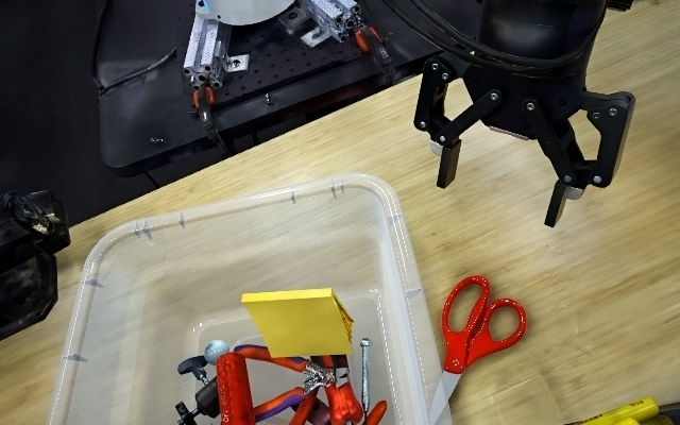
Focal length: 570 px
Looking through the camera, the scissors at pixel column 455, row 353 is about 49.8 centimetres away.
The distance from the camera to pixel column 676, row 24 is 66.4 centimetres.
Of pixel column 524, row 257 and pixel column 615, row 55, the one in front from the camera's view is pixel column 524, row 257.
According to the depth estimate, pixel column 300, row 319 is 47.4 centimetres from the camera.
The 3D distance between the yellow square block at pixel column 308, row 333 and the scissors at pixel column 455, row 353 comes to 13.0 centimetres.
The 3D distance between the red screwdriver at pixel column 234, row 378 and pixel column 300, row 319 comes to 8.1 centimetres.
